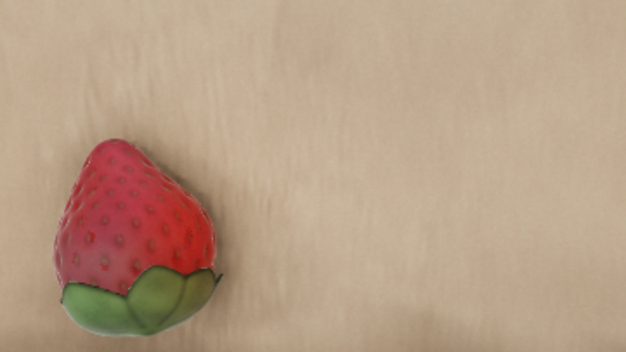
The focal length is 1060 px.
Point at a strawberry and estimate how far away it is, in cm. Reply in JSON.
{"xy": [165, 255], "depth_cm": 19.2}
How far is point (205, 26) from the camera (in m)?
0.20
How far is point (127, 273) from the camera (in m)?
0.19
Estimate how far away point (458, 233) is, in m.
0.19
